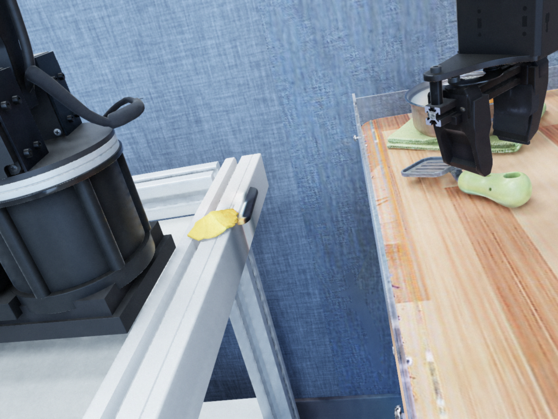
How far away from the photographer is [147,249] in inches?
11.50

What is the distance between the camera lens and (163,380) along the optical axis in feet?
0.748

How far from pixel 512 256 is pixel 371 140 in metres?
0.214

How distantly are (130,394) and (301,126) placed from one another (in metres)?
0.407

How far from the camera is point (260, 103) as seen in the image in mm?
560

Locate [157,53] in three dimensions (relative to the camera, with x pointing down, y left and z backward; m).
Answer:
(-0.184, 0.143, -0.543)

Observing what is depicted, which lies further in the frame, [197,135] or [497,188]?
[197,135]

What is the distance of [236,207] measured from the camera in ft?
1.254

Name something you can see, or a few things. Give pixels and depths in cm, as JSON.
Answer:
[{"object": "spatula", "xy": [519, 193], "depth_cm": 27.8}]

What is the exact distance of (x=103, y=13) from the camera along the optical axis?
0.528 metres

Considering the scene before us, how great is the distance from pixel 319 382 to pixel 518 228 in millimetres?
593

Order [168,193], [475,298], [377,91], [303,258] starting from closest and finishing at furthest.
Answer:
1. [475,298]
2. [168,193]
3. [377,91]
4. [303,258]

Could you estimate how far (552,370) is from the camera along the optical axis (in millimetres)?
183

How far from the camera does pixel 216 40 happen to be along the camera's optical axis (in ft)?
1.736

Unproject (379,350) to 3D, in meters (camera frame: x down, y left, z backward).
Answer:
(0.225, -0.161, -0.735)

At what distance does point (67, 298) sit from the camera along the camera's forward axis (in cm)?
26.0

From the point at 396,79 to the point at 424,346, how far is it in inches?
15.43

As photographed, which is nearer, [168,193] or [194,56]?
[168,193]
